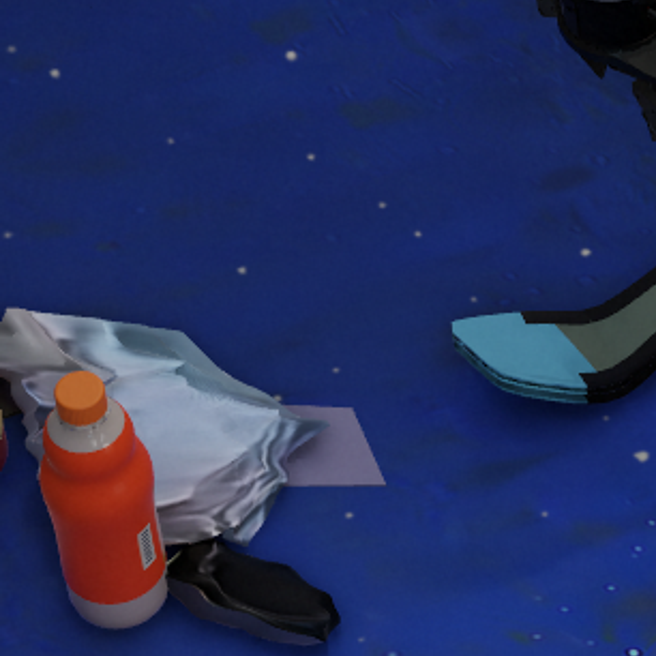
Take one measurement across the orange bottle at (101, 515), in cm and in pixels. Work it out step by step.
Real size ~ 6.4 cm
Opposite edges: (53, 525), (156, 504)
Apparent size = sqrt((156 - 53)**2 + (525 - 504)**2) = 105 px
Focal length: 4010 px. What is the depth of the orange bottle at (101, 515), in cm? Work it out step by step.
Distance = focal length * real size / apparent size = 4010 * 6.4 / 105 = 244.4 cm
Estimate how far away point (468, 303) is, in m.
2.725
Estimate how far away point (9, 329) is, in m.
2.671
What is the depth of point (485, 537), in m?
2.600
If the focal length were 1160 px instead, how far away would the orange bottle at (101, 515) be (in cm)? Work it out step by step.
Distance = focal length * real size / apparent size = 1160 * 6.4 / 105 = 70.7 cm
